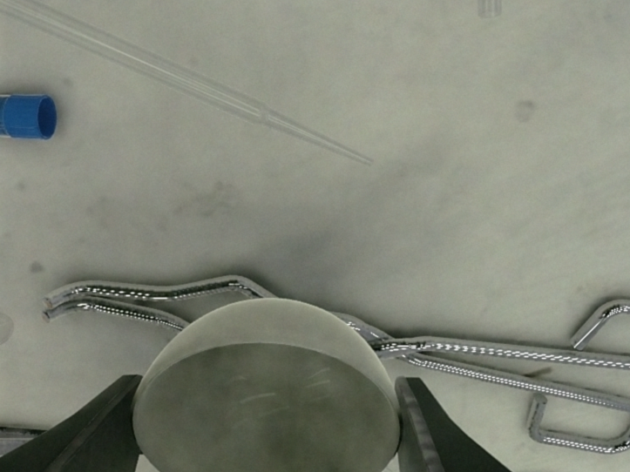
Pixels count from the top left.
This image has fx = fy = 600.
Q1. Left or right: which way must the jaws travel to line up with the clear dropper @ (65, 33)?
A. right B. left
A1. B.

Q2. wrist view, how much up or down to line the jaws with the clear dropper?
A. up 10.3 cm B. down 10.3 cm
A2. A.

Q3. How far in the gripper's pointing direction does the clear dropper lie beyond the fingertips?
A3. 0.5 cm.

